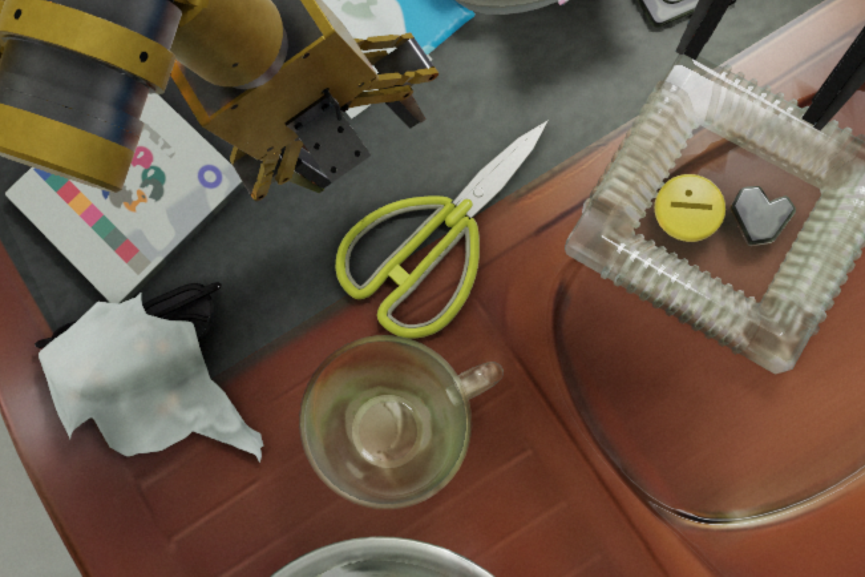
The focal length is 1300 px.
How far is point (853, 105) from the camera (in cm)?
93.3
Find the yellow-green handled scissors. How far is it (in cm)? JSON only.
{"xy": [481, 185], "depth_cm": 93.5}
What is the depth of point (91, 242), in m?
0.948
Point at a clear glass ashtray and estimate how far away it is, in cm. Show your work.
Location: (728, 108)
Edges: (620, 142), (847, 272)
Size in pixels = √((847 - 620)² + (272 - 142)²) = 262 px
Physical size ≈ 17.1 cm
Depth = focal length · physical size / size in pixels = 1300 · 17.1 / 262 = 84.8 cm
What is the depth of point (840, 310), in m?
0.896
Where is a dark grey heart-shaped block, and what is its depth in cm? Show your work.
Location: (767, 213)
Edges: (736, 196), (781, 231)
Size in pixels = √((781 - 736)² + (231 - 196)²) = 57 px
Physical size ≈ 3.8 cm
Depth = focal length · physical size / size in pixels = 1300 · 3.8 / 57 = 86.7 cm
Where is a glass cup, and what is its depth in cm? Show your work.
Location: (416, 436)
Edges: (301, 399), (468, 445)
Size in pixels = √((468 - 301)² + (445 - 399)²) = 173 px
Physical size ≈ 10.9 cm
Depth = focal length · physical size / size in pixels = 1300 · 10.9 / 173 = 81.9 cm
